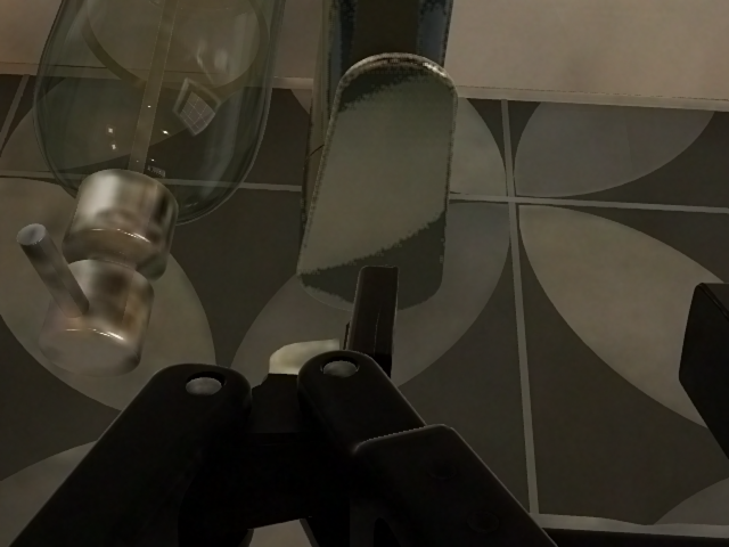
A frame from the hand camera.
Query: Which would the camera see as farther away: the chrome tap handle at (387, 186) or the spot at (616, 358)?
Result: the spot at (616, 358)
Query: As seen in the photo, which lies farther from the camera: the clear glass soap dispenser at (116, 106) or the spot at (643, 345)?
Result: the spot at (643, 345)
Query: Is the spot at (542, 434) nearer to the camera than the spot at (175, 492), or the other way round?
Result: the spot at (175, 492)
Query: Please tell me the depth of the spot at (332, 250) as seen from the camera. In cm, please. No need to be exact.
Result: 25 centimetres
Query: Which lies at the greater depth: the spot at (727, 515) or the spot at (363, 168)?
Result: the spot at (727, 515)
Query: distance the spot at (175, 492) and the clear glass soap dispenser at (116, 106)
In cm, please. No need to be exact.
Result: 17 centimetres
